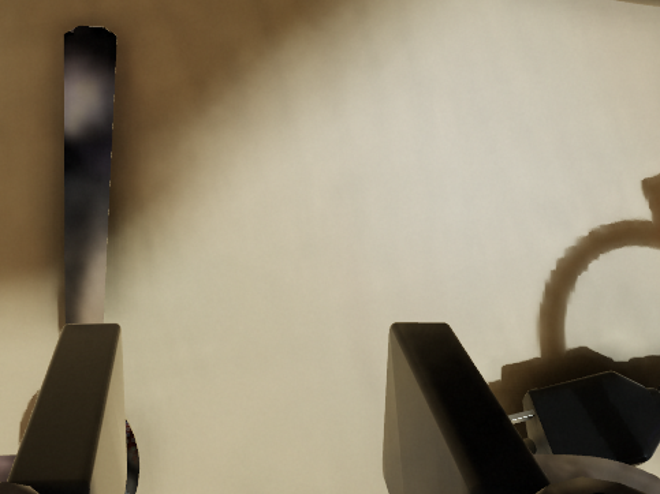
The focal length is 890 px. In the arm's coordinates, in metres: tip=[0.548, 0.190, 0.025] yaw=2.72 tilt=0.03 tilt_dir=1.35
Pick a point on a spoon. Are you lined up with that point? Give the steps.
Spoon: at (79, 157)
Spot straight below the gripper: (227, 166)
Offset right in the picture ≈ -0.037 m
Offset up in the picture ≈ 0.003 m
Picture right, in the arm's axes = (cos(yaw), sin(yaw)) = (cos(2.72), sin(2.72)) = (-0.912, 0.409)
Picture up, in the arm's axes = (-sin(yaw), cos(yaw)) = (-0.409, -0.912)
Move = offset right * picture right + offset up * picture up = -0.037 * (-0.912, 0.409) + 0.003 * (-0.409, -0.912) = (0.033, -0.018) m
New position = tip + move = (0.548, 0.190) + (0.033, -0.018) = (0.581, 0.172) m
Length of the move = sqrt(0.033^2 + (-0.018)^2) = 0.038 m
Lined up (within 0.02 m)? 0.038 >= 0.02, so no
